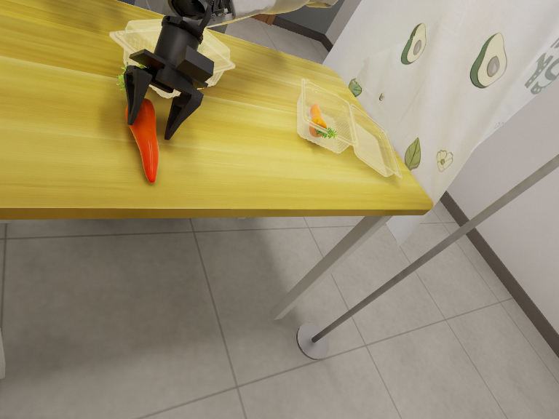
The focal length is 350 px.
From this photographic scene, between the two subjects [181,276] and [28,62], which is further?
[181,276]

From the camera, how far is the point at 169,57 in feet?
1.669

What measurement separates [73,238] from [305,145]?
2.881 ft

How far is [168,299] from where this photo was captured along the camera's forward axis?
1197 millimetres

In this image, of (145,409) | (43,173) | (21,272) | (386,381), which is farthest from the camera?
(386,381)

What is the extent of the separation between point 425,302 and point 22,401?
1679 millimetres

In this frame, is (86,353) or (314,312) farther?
(314,312)

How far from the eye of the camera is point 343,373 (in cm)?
133.0

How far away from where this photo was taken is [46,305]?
3.334ft

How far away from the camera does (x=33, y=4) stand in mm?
648

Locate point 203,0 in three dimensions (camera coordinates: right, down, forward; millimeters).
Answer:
(-109, -301, 508)

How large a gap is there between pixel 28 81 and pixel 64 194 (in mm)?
222

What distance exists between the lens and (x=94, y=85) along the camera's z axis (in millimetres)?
586

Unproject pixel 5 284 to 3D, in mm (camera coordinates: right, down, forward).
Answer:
(-778, 214, 1002)

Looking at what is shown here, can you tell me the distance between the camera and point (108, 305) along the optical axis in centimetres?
109.6

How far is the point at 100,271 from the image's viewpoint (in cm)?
114.9

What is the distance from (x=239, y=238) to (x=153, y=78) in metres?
1.026
